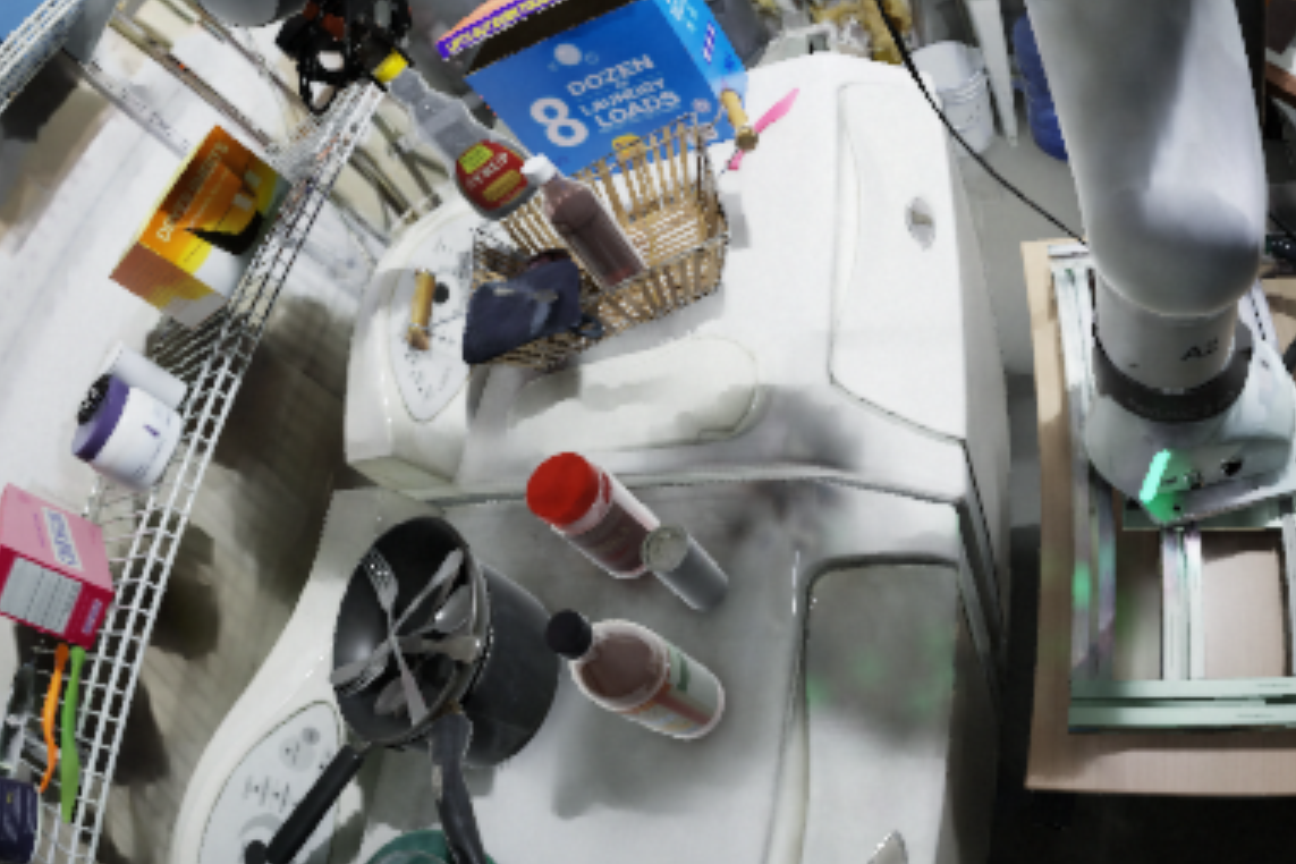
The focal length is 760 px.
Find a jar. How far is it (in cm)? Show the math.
Pixel: (603, 522)
Opposite edges: (588, 557), (634, 497)
Size in pixels = √((634 − 588)² + (557 − 497)²) = 76 px
True size ≈ 6.5 cm
Distance = focal length × true size ÷ size in pixels = 760 × 6.5 ÷ 76 = 65.0 cm
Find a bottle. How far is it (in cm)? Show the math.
Pixel: (685, 699)
Opposite edges: (625, 717), (675, 646)
Size in pixels = √((675 − 625)² + (717 − 646)²) = 87 px
True size ≈ 6.1 cm
Distance = focal length × true size ÷ size in pixels = 760 × 6.1 ÷ 87 = 53.3 cm
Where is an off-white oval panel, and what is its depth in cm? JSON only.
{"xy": [682, 403], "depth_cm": 74.1}
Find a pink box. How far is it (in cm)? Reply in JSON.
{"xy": [52, 545], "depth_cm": 60.3}
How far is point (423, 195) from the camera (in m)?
1.433
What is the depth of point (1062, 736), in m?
0.533
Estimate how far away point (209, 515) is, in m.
1.006
